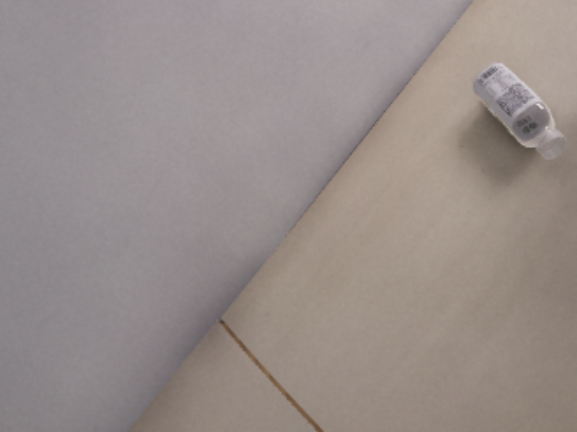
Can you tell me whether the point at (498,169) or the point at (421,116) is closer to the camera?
the point at (498,169)
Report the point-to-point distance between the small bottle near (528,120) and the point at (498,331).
around 275mm
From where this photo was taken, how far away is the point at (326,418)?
around 623mm
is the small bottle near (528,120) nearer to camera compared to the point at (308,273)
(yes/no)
yes
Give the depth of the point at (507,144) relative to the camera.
around 663mm
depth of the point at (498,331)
around 546mm
